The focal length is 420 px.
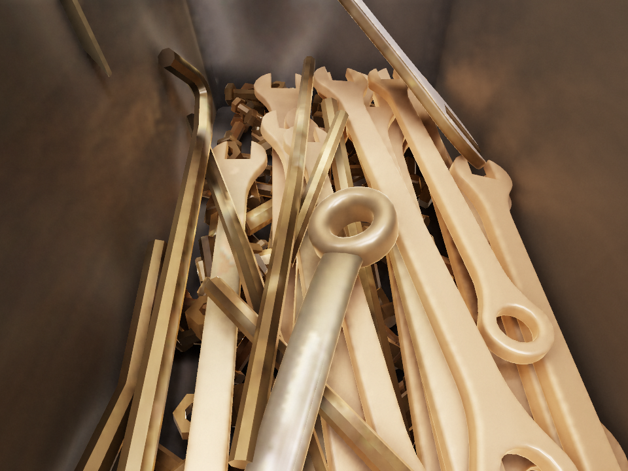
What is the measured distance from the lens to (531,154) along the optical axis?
0.384 feet

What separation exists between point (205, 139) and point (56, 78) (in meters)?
0.055

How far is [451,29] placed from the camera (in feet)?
0.578

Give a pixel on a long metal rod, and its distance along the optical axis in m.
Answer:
[253, 296], 0.096 m

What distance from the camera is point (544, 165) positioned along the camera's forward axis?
111mm

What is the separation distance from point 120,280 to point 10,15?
0.180 ft

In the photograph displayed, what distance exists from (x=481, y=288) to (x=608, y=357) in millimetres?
31

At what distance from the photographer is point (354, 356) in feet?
0.276

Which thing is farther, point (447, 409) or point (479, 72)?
point (479, 72)

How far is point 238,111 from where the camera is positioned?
18.4 cm

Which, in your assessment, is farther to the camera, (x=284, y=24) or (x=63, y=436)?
(x=284, y=24)

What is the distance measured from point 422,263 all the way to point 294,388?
0.133 feet

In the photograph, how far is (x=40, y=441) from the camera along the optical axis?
6.9cm

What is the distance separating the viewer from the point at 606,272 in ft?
0.292

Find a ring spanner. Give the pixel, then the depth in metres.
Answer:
(352, 203), 0.096 metres

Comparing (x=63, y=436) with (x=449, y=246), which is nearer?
(x=63, y=436)

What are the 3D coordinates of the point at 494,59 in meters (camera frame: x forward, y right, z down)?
(0.138, 0.059, -0.058)

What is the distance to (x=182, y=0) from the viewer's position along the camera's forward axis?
16.6cm

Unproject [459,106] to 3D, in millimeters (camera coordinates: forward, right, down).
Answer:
(169, 59, -52)
